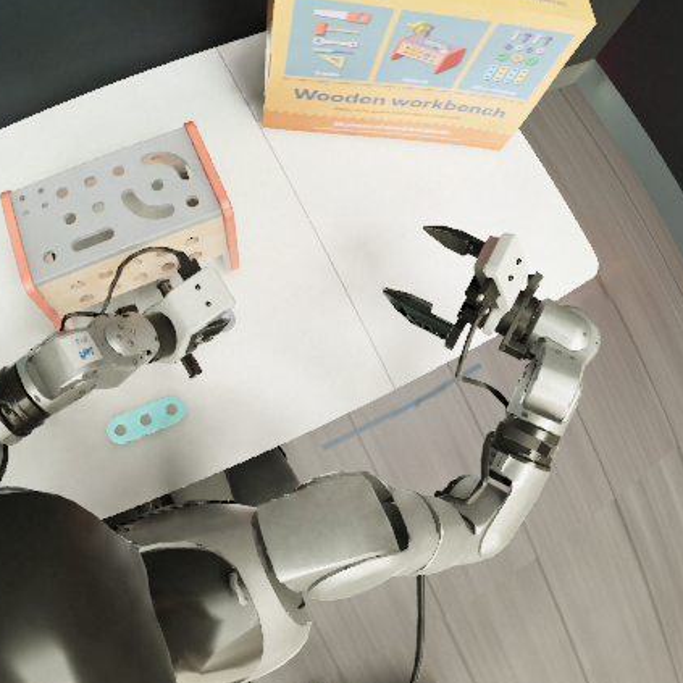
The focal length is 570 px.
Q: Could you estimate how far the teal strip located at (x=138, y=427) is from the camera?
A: 0.68 m
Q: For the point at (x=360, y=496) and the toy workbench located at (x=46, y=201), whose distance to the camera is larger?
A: the toy workbench located at (x=46, y=201)
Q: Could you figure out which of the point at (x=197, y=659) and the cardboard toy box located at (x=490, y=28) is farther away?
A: the cardboard toy box located at (x=490, y=28)
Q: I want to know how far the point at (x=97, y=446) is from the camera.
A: 0.67 m
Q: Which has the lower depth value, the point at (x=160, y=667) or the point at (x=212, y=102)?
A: the point at (x=160, y=667)
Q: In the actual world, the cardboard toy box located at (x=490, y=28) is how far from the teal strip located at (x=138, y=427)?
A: 0.64 m
